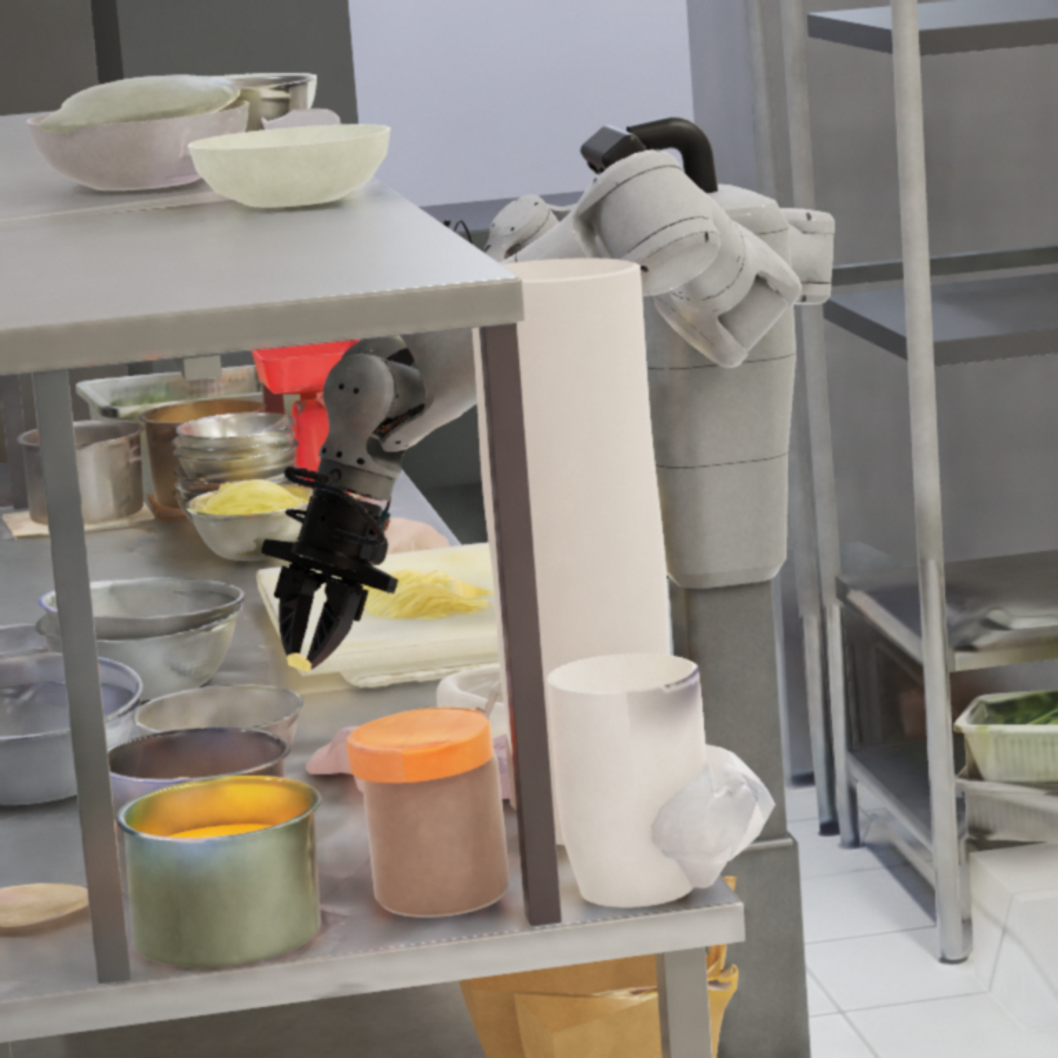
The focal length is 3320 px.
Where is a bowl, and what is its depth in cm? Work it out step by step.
Location: (132, 152)
Edge pixels: (34, 144), (246, 122)
Size in pixels = √((246 - 34)² + (144 - 122)²) = 213 px
True size ≈ 22.6 cm
Depth = focal length × true size / size in pixels = 3320 × 22.6 / 213 = 352.3 cm
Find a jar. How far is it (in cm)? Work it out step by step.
Location: (448, 805)
Edge pixels: (413, 709), (453, 914)
Size in pixels = √((453 - 413)² + (914 - 709)²) = 209 px
True size ≈ 18.3 cm
Depth = focal length × true size / size in pixels = 3320 × 18.3 / 209 = 290.7 cm
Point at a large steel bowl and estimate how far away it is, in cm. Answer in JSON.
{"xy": [145, 613], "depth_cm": 378.0}
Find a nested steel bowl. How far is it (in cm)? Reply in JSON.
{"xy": [243, 452], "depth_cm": 438.4}
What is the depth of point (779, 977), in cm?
373.1
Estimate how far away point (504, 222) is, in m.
4.051
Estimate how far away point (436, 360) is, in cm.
314.5
